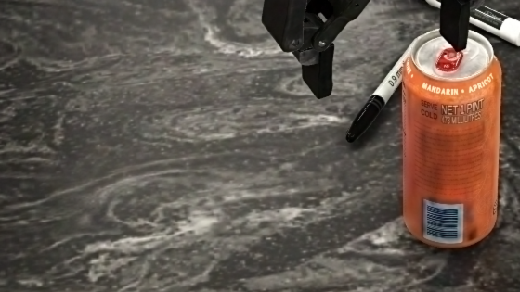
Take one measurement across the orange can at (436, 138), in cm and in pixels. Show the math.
Real size ≈ 6.5 cm
Edges: (403, 138), (499, 138)
Apparent size = 499 - 403 = 96 px
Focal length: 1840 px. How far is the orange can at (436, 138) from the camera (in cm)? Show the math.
Distance = focal length · real size / apparent size = 1840 · 6.5 / 96 = 124.6 cm
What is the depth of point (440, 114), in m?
1.22
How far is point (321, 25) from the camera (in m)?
1.04
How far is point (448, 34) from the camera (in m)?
1.12
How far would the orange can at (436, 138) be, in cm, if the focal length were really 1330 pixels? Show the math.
Distance = focal length · real size / apparent size = 1330 · 6.5 / 96 = 90.1 cm
